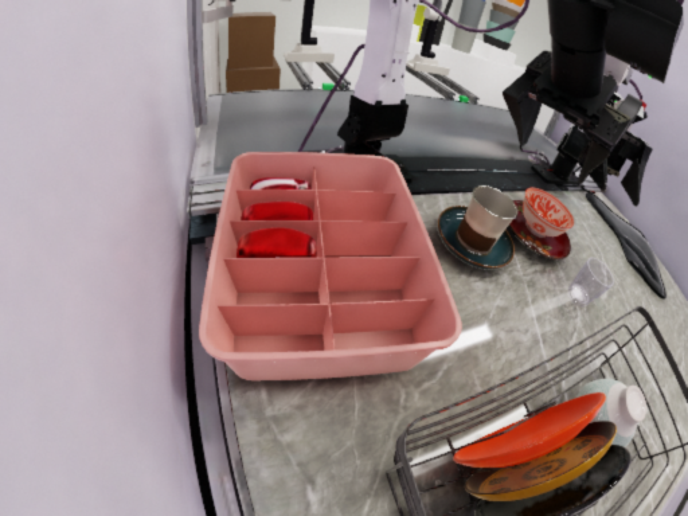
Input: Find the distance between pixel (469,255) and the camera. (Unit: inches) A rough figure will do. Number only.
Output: 18
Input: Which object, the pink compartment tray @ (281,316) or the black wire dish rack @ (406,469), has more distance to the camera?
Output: pink compartment tray
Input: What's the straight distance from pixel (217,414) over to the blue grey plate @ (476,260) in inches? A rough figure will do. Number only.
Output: 16
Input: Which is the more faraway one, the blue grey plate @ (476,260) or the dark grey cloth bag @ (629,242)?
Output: dark grey cloth bag
